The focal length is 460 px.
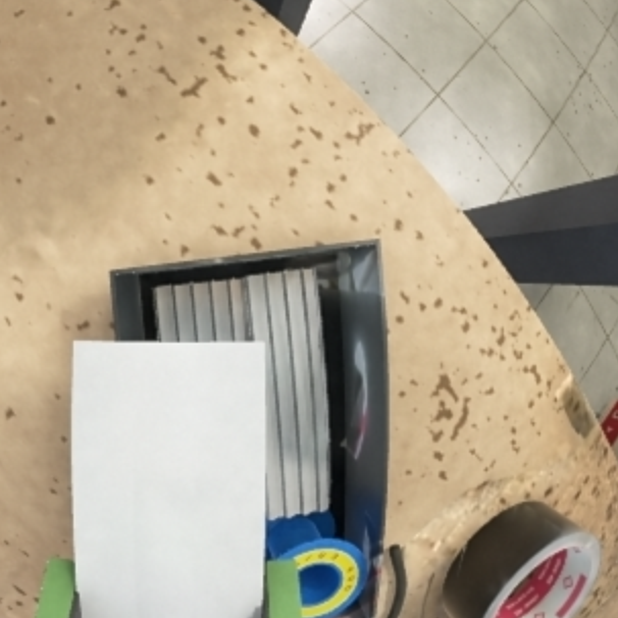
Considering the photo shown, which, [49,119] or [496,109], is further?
[496,109]

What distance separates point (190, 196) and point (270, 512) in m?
0.150

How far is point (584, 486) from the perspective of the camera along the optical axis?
280mm

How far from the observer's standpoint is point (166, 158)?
7.79 inches

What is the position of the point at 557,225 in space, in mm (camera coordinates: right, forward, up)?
(386, 627, 113)

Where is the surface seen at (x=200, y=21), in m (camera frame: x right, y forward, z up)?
(-0.048, 0.196, 0.146)

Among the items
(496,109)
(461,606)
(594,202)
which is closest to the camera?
(461,606)

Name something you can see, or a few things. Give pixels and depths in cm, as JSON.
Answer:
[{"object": "light grey block", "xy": [162, 555], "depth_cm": 8.3}, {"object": "tape roll", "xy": [482, 563], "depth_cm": 23.3}]

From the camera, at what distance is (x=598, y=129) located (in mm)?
1222

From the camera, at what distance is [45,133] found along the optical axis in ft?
0.598

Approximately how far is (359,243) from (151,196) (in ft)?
0.330

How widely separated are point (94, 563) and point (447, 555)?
0.795 ft

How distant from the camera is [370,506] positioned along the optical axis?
19.2cm

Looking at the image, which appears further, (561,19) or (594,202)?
(561,19)

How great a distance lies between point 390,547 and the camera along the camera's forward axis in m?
0.241

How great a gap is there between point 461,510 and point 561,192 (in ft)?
2.045

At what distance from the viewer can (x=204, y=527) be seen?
0.086 meters

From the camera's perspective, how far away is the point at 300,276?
7.42 inches
